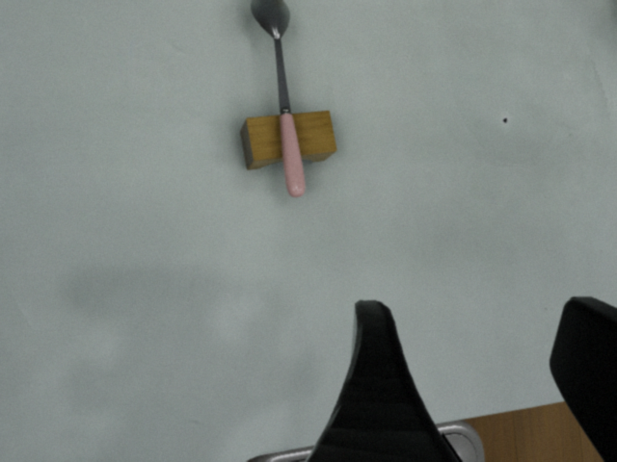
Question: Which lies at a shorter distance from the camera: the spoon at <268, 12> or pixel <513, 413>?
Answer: the spoon at <268, 12>

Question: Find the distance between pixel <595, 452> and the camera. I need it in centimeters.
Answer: ~132.9 cm

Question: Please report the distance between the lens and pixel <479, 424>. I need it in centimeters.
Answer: ~124.1 cm

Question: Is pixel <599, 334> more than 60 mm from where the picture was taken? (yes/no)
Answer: yes

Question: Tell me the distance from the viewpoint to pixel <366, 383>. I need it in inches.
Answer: ~3.1 in

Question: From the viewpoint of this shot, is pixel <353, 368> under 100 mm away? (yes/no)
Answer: yes

